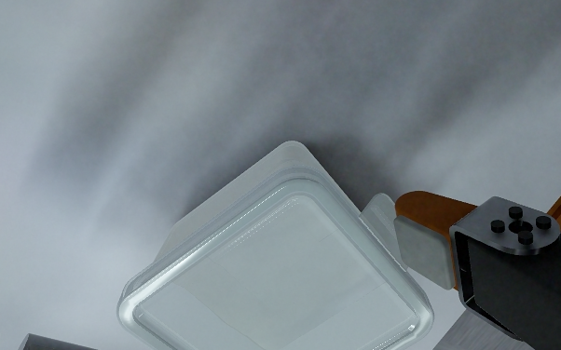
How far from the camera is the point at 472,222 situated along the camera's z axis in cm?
12.2

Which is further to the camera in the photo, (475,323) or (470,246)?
(475,323)

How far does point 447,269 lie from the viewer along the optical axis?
0.134m

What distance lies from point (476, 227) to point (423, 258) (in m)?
0.028

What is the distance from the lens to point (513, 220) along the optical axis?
0.117m

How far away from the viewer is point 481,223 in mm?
120

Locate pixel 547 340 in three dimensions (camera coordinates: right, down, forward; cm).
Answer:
(7.2, 4.5, 10.7)

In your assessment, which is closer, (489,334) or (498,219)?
(498,219)

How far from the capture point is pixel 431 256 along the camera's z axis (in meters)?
0.137

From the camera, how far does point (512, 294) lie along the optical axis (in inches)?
4.46

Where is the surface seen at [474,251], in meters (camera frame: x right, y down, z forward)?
(0.059, 0.023, 0.122)

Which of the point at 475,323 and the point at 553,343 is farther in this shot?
the point at 475,323

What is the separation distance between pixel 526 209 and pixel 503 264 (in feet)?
0.068

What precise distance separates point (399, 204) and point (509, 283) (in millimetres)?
49

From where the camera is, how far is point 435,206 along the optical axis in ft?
0.473

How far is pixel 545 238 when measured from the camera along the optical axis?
107mm

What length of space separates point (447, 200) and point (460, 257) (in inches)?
0.89
